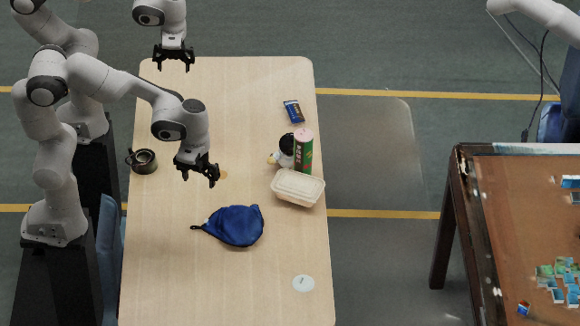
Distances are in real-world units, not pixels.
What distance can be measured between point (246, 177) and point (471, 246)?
84.3 cm

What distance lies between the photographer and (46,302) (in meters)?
4.377

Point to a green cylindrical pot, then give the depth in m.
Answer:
(147, 161), 3.921 m

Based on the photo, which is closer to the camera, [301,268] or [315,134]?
[301,268]

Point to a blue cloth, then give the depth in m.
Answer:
(248, 220), 3.734 m

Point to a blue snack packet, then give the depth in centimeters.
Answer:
[296, 117], 417.4 centimeters

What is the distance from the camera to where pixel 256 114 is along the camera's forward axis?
4.219 m

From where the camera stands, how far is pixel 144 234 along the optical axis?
376.4 centimetres

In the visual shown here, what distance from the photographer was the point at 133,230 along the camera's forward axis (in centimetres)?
377.5

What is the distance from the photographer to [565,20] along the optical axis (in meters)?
3.899

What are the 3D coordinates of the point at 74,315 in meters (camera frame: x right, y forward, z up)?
(-0.775, 3.982, -0.550)

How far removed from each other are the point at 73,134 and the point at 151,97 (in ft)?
0.994

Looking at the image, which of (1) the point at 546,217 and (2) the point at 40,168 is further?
(1) the point at 546,217

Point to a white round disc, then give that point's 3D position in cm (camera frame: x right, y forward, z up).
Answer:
[299,282], at (3.1, 362.7, -39.4)

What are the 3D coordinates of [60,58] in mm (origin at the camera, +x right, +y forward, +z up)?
(-687, 3304, 313)

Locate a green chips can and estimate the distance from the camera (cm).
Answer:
(306, 157), 387.7 cm

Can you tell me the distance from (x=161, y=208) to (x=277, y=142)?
53.2 cm

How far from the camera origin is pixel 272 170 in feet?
13.130

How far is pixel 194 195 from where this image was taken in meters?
3.903

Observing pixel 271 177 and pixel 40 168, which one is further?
pixel 271 177

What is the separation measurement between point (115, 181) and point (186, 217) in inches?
24.00

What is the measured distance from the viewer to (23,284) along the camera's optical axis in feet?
14.554
